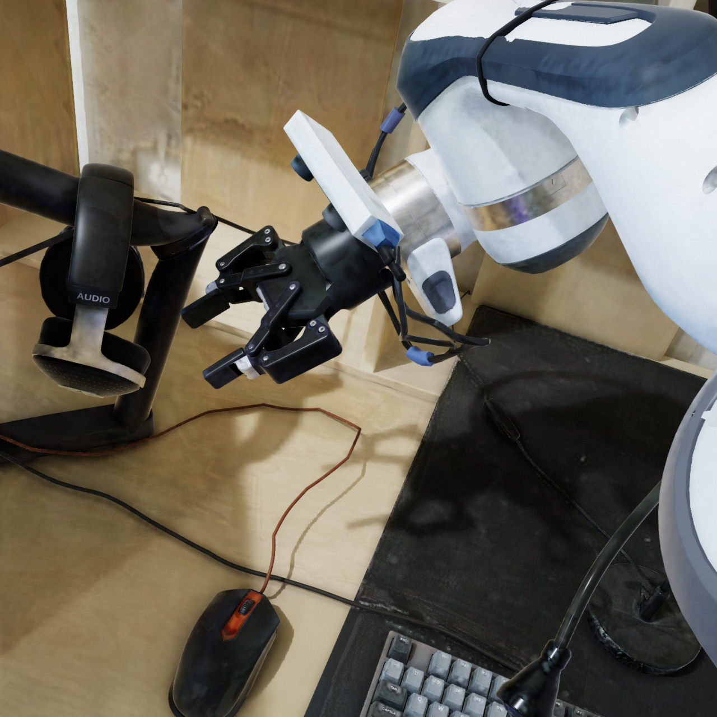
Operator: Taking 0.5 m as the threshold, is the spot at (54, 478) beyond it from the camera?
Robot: Yes
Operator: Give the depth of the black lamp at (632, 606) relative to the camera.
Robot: 0.737 m
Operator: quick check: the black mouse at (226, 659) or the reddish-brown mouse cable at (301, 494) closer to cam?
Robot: The black mouse
